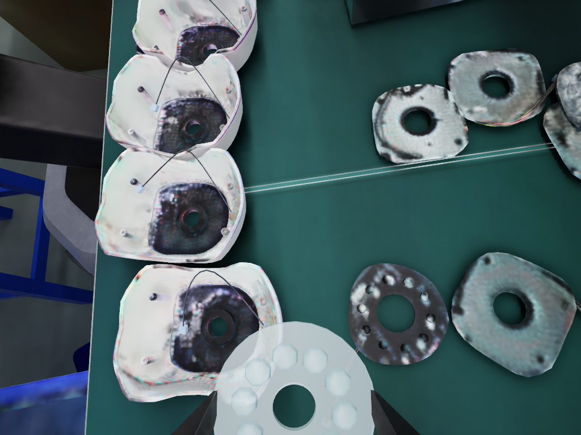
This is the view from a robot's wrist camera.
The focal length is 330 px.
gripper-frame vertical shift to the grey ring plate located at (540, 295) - 1.4 centimetres up
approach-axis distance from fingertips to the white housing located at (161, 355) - 6.6 centimetres
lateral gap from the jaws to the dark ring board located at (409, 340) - 6.6 centimetres to the right
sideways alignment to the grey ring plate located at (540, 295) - 13.5 centimetres to the right
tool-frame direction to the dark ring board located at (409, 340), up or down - down
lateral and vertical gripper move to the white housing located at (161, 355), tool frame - 7.5 centimetres to the left, 2.3 centimetres down
